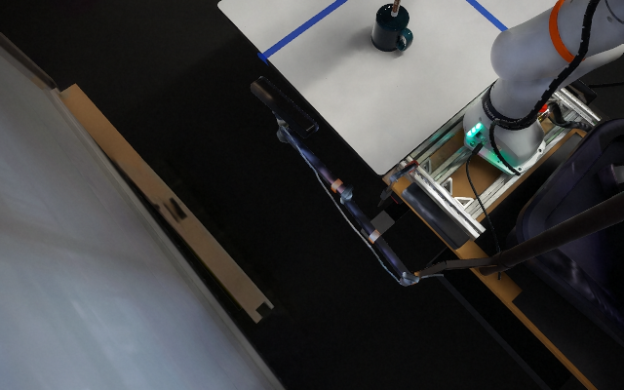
**Question:** I need to know: is pixel (540, 91) nearer the camera than pixel (538, 125) is?
**Answer:** Yep.

**Question:** Give me the range from the camera to the dark teal mug seen at (386, 28). Tell me briefly.
**Answer:** The dark teal mug seen at (386, 28) has a depth from the camera of 1166mm.

**Question:** Depth check: is pixel (444, 12) in front of pixel (522, 141) from the camera's point of view?
**Answer:** Nope.

